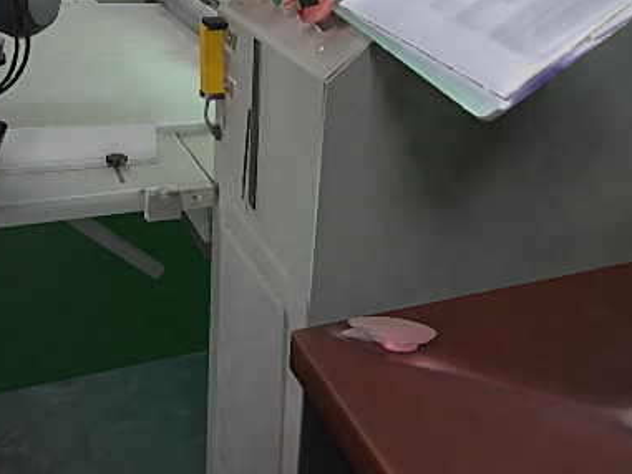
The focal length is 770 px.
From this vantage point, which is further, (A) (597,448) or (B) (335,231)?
(B) (335,231)

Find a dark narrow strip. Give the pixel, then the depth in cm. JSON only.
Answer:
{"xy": [256, 130], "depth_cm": 100.6}

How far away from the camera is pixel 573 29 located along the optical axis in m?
0.631

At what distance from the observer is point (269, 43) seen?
0.934 metres

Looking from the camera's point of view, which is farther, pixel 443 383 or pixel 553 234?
pixel 553 234

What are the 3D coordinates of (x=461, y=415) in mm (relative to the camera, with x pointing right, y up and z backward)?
(151, -181, -802)

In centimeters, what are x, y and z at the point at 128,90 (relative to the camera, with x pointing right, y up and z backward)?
(-37.1, 29.5, -154.3)

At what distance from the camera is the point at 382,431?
0.775 meters

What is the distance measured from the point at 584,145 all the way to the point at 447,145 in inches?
8.78

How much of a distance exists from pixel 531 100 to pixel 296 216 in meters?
0.323

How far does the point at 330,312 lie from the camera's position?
943 mm

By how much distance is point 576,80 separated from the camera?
0.938 metres

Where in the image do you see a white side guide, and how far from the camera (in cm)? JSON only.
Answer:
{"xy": [92, 146], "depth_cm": 123.1}

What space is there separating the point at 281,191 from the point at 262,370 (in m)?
0.284

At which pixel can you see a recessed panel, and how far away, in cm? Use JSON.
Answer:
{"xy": [247, 347], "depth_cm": 116.0}

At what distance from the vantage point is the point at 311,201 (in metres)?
0.876

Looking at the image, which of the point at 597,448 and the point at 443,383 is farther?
the point at 443,383

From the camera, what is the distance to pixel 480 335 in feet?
3.062

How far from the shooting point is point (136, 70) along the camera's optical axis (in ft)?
5.484

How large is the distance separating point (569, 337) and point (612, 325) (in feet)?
0.240
